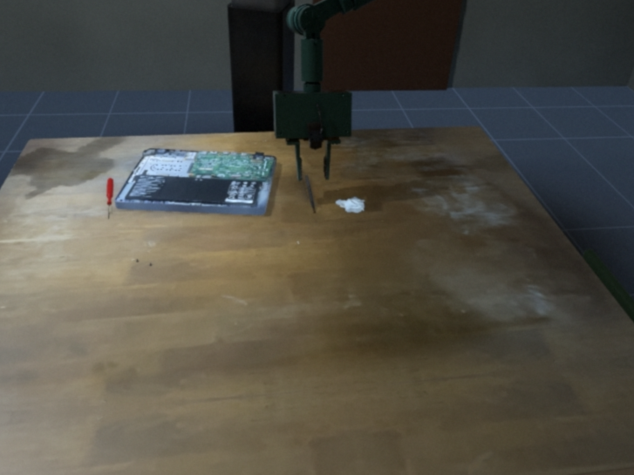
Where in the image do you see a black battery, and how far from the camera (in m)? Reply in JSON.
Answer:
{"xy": [146, 185], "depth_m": 1.194}

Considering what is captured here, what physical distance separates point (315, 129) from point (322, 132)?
1.6cm

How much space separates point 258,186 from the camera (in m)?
1.207

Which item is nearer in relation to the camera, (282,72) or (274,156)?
(274,156)

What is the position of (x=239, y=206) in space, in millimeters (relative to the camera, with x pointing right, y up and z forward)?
(-155, 64, 1157)

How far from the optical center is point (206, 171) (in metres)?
1.247

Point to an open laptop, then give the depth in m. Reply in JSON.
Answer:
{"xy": [163, 164], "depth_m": 1.276}

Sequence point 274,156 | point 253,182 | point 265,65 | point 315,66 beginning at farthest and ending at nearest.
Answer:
point 265,65, point 274,156, point 253,182, point 315,66

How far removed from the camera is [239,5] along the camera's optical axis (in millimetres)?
1375

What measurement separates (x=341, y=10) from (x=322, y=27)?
0.228 ft

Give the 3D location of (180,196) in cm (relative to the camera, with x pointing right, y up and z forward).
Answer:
(-27.3, 8.4, 116.6)

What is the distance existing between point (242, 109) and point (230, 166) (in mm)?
322

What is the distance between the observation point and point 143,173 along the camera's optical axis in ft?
4.081

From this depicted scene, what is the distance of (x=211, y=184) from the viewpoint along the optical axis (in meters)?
1.206

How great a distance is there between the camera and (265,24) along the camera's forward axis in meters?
1.379

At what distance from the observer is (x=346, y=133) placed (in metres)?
1.136

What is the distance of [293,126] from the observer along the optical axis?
3.661ft

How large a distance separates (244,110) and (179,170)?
350 millimetres

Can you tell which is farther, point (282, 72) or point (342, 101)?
point (282, 72)
